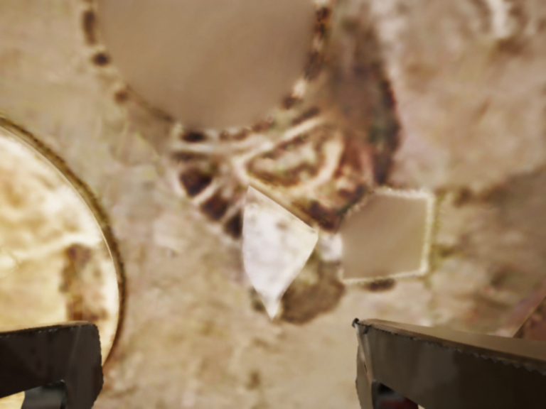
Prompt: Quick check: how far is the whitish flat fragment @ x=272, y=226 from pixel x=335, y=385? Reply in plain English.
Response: That's roughly 3.3in.

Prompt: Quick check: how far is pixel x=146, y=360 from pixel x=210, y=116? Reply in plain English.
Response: That's roughly 4.6in.

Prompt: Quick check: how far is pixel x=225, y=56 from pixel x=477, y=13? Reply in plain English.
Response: That's roughly 3.3in.

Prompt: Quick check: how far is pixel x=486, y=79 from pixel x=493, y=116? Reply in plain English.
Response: That's roughly 0.5in.

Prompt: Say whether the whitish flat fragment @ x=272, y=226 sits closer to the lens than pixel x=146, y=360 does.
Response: yep

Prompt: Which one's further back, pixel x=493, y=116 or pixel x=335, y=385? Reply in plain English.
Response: Pixel x=335, y=385 is further away.

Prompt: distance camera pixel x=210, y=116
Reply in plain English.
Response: Estimated at 5.8in.

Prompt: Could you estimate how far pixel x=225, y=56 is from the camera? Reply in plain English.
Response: 5.4in, roughly.

